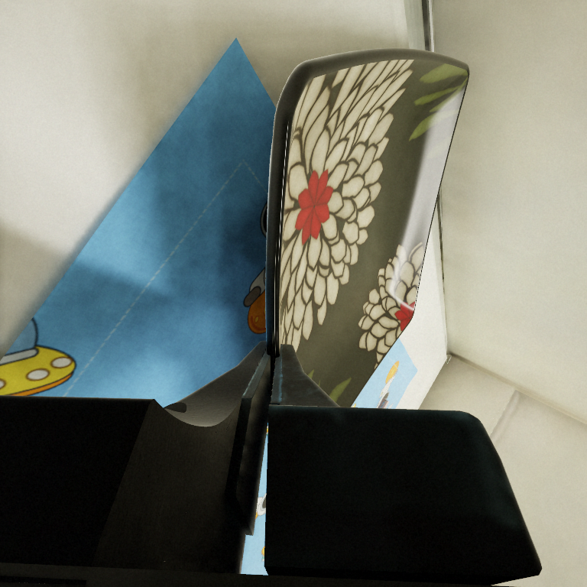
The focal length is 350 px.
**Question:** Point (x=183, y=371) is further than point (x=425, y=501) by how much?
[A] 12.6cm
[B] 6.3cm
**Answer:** A

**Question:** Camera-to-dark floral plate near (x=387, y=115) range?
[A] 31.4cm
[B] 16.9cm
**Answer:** B

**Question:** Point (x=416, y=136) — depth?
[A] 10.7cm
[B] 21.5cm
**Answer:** B

